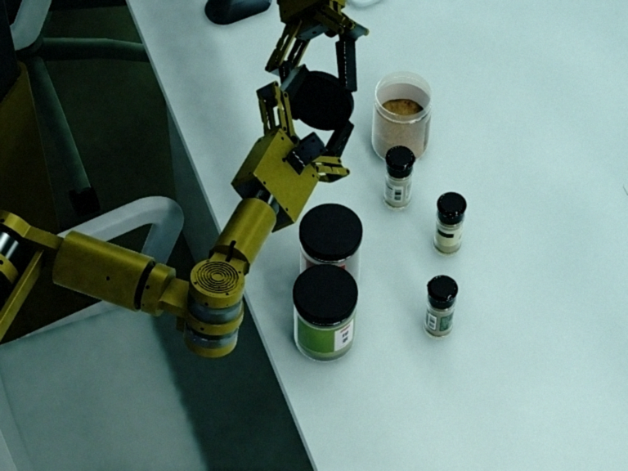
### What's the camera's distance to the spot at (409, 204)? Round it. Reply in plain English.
Estimated at 2.6 metres.

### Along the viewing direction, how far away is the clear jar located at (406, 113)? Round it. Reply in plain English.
Its depth is about 2.7 metres.

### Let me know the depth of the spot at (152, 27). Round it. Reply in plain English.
Depth: 2.8 metres.

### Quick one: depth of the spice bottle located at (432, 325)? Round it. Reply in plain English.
It's about 2.5 metres away.

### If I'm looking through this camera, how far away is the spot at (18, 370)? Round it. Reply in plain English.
Its depth is about 2.8 metres.

